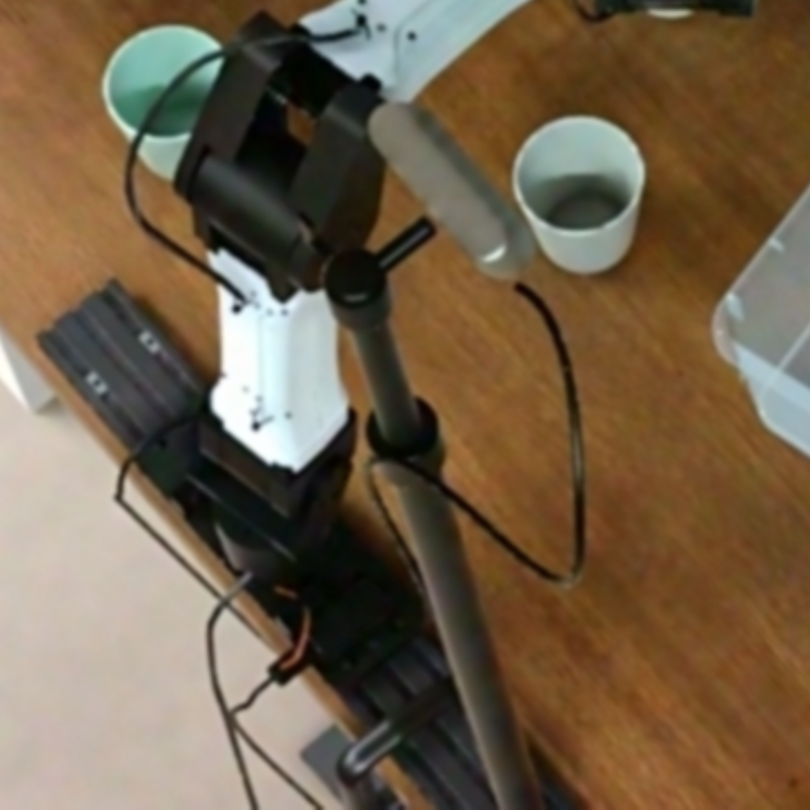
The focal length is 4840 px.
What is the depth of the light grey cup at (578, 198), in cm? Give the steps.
Physical span ≈ 9.5 cm
Edge pixels: (578, 118), (578, 270)
Span in pixels = 270 - 118 = 152 px
Depth = focal length * physical span / span in pixels = 4840 * 9.5 / 152 = 302.5 cm
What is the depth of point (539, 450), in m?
2.892
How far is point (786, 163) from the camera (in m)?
2.973
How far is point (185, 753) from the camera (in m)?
3.585
